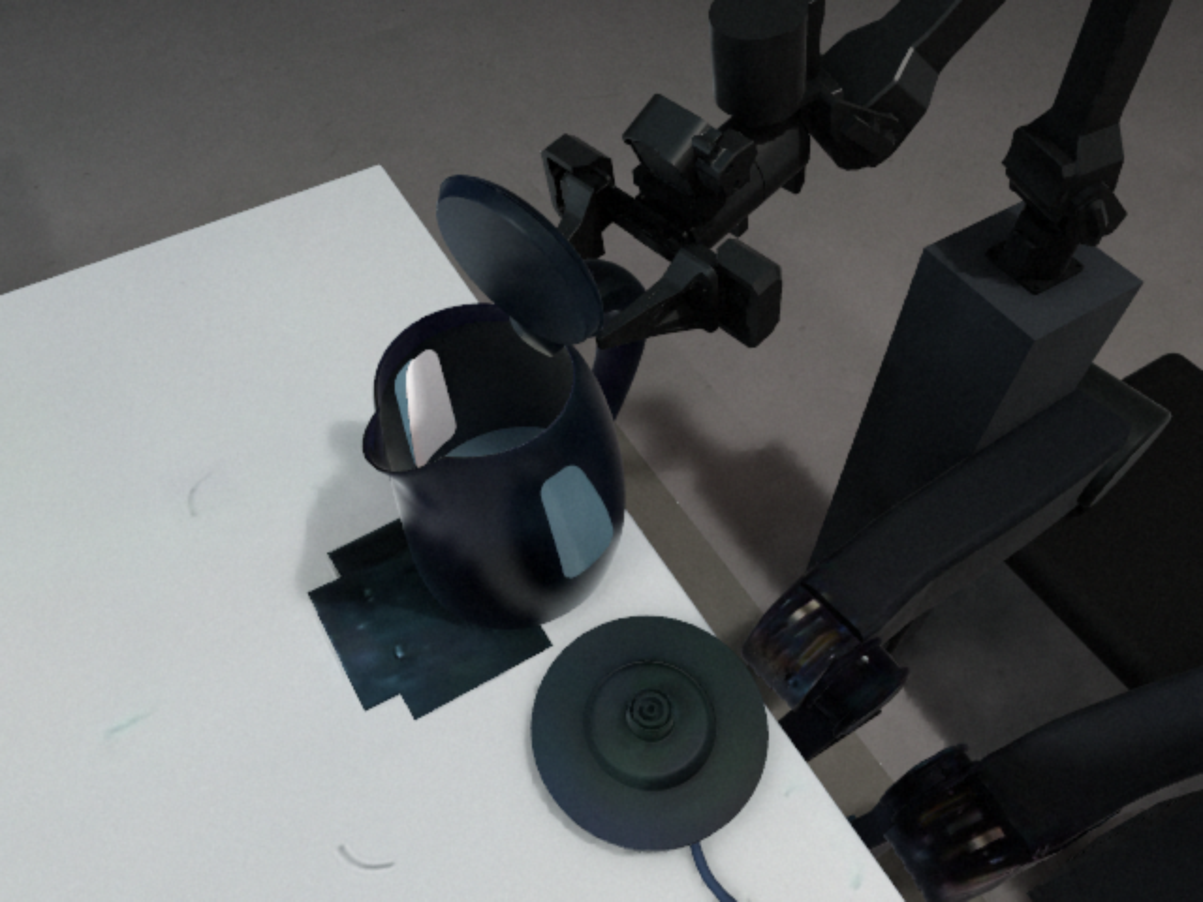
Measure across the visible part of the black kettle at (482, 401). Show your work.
Physical size: about 14.7 cm
Opposite edges: (374, 381), (614, 427)
Size in the image = sqrt((614 - 374)^2 + (427 - 381)^2) = 244 px
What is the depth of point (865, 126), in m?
0.579
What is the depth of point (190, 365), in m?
0.789
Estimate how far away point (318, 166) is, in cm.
214.7
